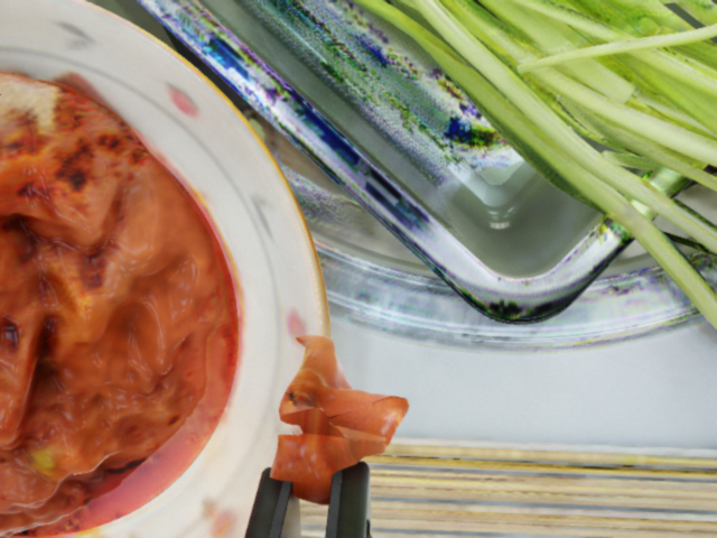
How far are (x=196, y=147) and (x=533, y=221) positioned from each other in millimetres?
138

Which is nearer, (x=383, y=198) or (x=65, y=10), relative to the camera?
(x=65, y=10)

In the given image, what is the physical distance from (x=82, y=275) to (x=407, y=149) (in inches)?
5.51

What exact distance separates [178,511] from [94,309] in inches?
3.47

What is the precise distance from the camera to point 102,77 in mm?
266

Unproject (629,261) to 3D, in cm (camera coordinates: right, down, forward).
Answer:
(11.0, -0.3, 31.9)

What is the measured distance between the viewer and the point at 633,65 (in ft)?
0.801

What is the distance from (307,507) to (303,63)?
178 mm

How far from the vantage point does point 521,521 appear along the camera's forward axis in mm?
309

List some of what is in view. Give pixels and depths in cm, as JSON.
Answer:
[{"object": "green stalk", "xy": [484, 98], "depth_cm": 26.1}, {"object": "red marinated meat slice", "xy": [363, 418], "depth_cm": 16.4}, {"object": "bare skewer", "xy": [454, 523], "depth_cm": 30.9}]

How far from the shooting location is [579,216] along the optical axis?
287 millimetres

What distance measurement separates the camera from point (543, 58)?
0.245m

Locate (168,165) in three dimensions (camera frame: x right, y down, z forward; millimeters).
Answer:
(-67, -37, 278)

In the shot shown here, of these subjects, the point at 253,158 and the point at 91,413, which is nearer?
the point at 253,158

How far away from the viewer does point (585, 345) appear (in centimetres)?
30.1

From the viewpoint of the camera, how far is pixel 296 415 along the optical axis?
6.03 inches

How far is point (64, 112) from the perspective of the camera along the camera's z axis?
262 millimetres

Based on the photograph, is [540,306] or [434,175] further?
[434,175]
